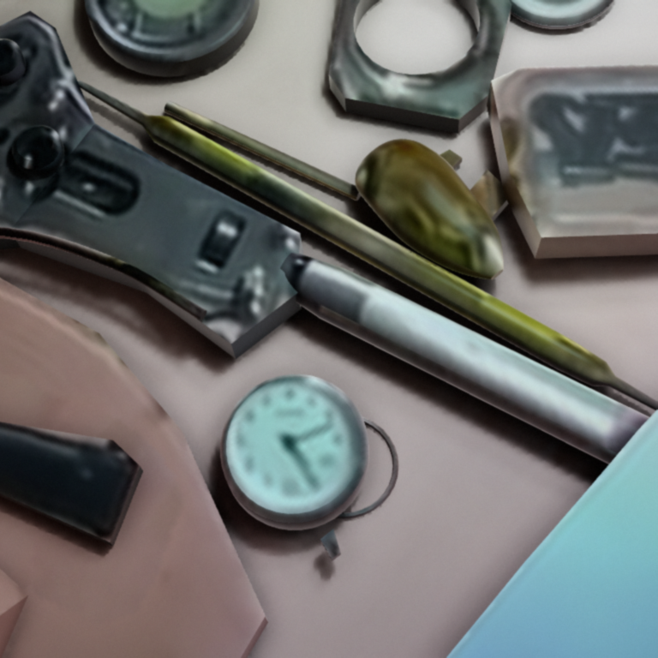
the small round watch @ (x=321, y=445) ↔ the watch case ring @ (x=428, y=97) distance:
67mm
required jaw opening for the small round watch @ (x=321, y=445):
24mm
